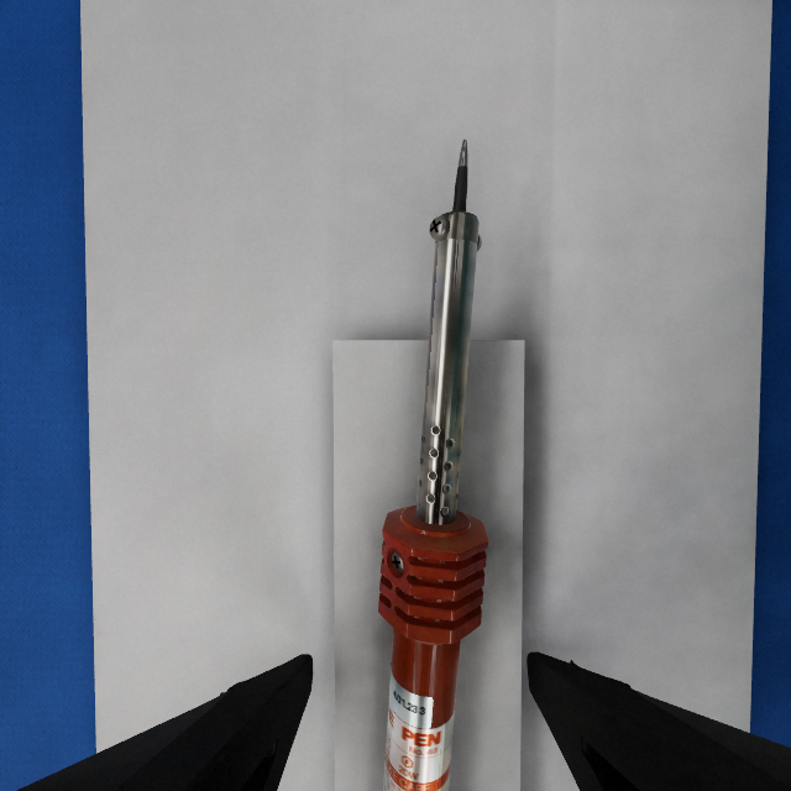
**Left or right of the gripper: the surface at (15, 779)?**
left

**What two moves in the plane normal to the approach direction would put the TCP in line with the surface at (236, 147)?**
left 59 mm / up 156 mm

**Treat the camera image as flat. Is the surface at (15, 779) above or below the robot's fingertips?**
below

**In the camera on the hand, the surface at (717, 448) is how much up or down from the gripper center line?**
up 59 mm

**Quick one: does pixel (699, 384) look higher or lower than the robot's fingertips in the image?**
higher

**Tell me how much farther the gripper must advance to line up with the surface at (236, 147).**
17 mm

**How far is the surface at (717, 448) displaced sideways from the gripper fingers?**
right 98 mm

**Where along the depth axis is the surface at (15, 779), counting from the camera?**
143 mm

